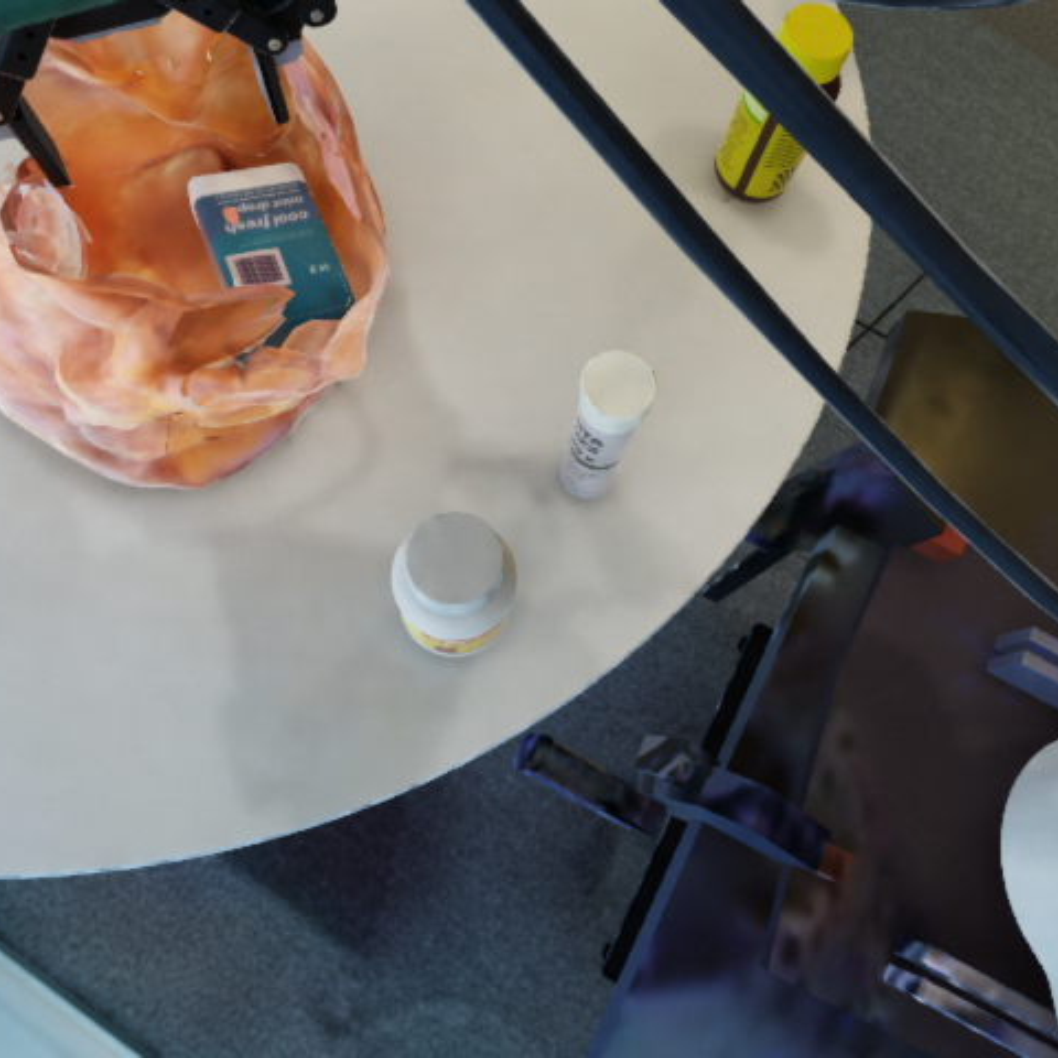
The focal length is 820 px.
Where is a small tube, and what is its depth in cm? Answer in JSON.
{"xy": [600, 450], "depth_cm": 37.6}
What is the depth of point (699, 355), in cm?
48.3
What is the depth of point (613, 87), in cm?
53.2
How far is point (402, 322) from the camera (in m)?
0.464
